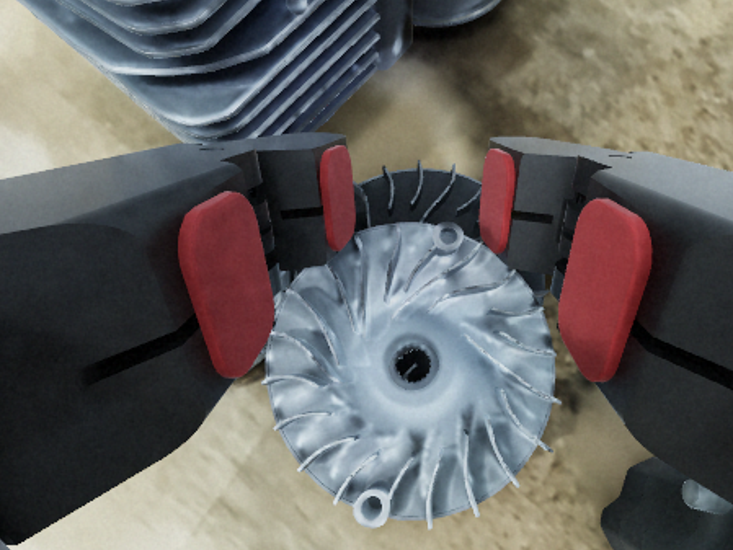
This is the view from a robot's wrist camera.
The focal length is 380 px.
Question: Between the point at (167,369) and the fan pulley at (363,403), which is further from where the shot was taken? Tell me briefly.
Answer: The fan pulley at (363,403).

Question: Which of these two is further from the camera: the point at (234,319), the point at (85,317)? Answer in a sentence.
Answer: The point at (234,319) lies farther out.

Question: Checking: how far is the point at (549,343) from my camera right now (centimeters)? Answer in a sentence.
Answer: That's 15.1 centimetres.

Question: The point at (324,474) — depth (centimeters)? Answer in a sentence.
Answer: I'd say 15.2 centimetres.

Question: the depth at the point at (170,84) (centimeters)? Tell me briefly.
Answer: Approximately 16.2 centimetres.

